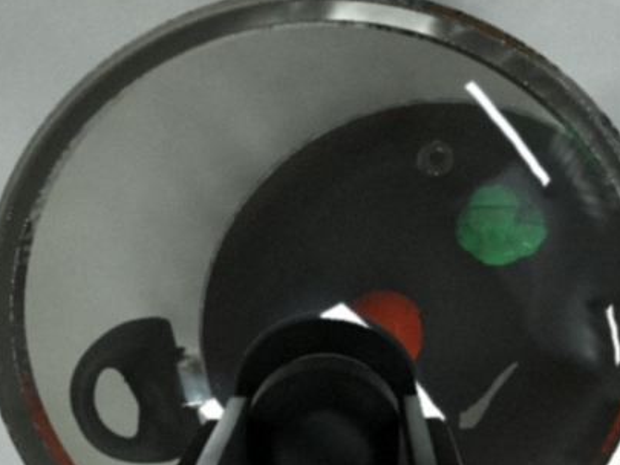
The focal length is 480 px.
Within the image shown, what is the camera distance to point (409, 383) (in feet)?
0.47

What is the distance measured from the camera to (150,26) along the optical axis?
0.34 metres

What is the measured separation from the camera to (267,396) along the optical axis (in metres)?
0.13

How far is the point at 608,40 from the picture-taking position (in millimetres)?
314

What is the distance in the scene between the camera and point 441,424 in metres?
0.13

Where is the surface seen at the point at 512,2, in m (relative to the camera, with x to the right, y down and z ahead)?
(0.132, -0.148, 0.317)

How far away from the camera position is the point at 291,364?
0.435 feet

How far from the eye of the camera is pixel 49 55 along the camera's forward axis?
352mm

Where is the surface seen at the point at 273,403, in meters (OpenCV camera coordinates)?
(-0.009, 0.045, 0.125)

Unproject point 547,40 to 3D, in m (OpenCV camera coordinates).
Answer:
(0.158, -0.126, 0.318)

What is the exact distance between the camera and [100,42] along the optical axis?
0.35m

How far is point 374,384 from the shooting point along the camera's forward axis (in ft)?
0.41
